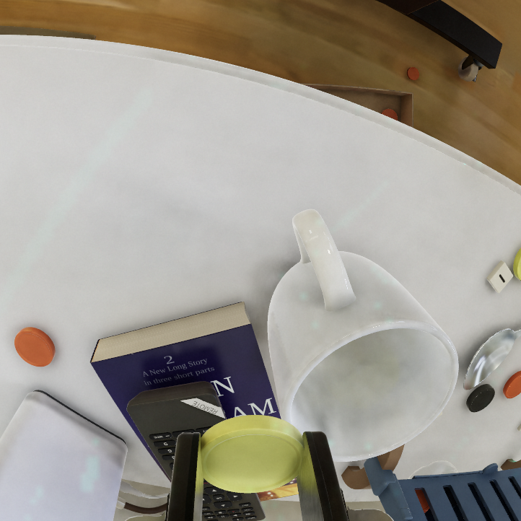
Along the approach direction, how far must the gripper still advance to reach the orange-red token at (42, 355)?
A. 0.126m
B. 0.183m
A. 0.126m
Along the approach direction, how far must the gripper still advance to reach the white mug at (328, 316)?
A. 0.108m
B. 0.050m
B. 0.050m
Along the approach direction, how far must the gripper still advance to reach the metal utensil?
A. 0.065m
B. 0.045m
C. 0.093m
D. 0.135m
D. 0.135m
Is the orange-red token at (42, 355) on the gripper's right or left side?
A. right
B. left
B. left
Could you work out how far sideways the hand needs to shift to line up with the white mug at (328, 316)?
A. left: 0.033m
B. right: 0.033m
B. right: 0.033m
Which side would I find the metal utensil on relative to my fingers, left or right?
A. left
B. right
B. right
